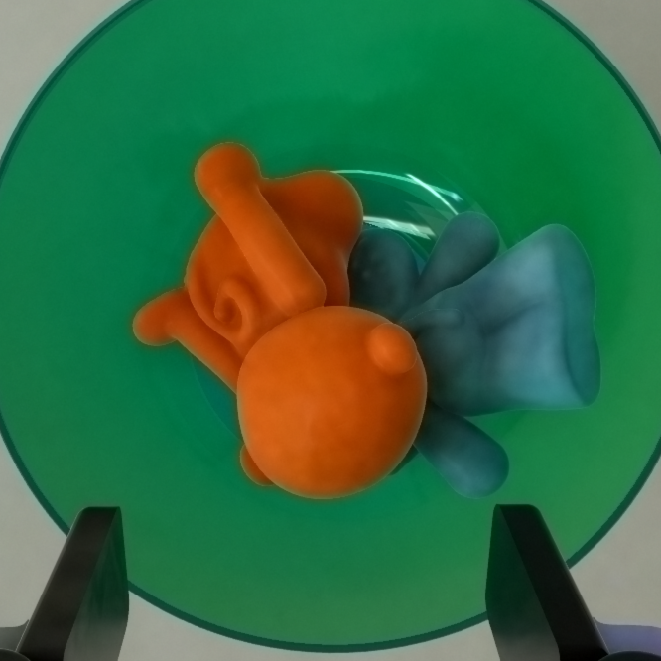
Could you check which is nearer to the camera, the orange toy at [277, 244] or point [37, 549]?
The orange toy at [277, 244], by the look of it.
Could you check which is nearer to the camera, point [284, 223] or point [49, 68]?
Point [284, 223], by the look of it.
Could you check which is nearer to the camera, point [67, 18] or point [501, 602]?
Point [501, 602], by the look of it.
